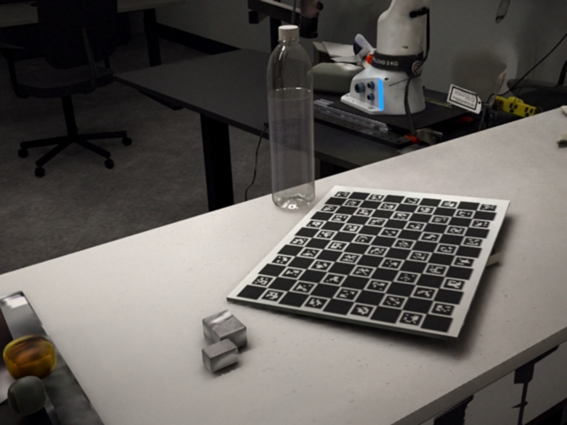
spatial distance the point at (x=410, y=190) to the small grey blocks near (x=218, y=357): 55.5 cm
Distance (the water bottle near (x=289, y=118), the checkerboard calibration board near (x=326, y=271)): 26.3 cm
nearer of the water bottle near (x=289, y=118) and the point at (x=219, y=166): the water bottle near (x=289, y=118)
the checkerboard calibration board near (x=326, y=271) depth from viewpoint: 90.0 cm
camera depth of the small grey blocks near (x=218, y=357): 73.4 cm
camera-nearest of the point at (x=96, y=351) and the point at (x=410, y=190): the point at (x=96, y=351)
